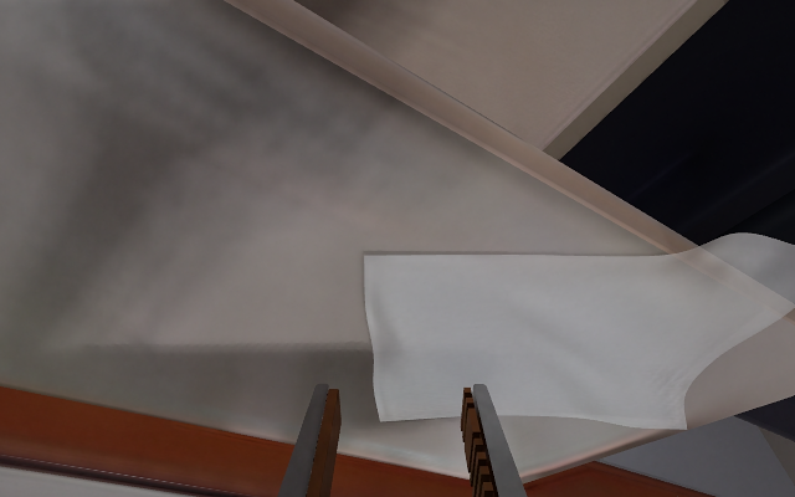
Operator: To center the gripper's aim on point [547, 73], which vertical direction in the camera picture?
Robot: Go up to aim at point [547, 73].
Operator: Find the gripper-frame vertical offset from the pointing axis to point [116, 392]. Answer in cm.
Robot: Move 2.0 centimetres down.
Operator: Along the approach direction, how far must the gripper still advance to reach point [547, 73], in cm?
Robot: About 22.0 centimetres.
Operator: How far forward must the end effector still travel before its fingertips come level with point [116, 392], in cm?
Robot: Still 2.6 centimetres.
